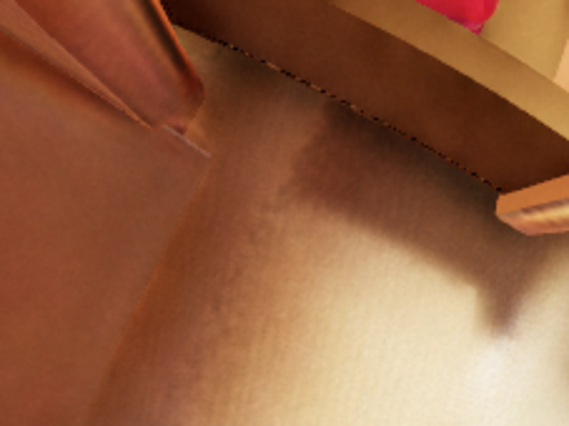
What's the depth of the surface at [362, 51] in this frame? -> 8.0 cm
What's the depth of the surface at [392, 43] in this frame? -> 7.2 cm
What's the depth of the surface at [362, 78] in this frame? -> 9.1 cm
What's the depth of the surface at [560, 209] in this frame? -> 8.1 cm
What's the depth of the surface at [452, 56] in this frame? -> 6.9 cm
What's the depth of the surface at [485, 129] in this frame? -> 8.1 cm
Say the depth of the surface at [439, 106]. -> 8.4 cm
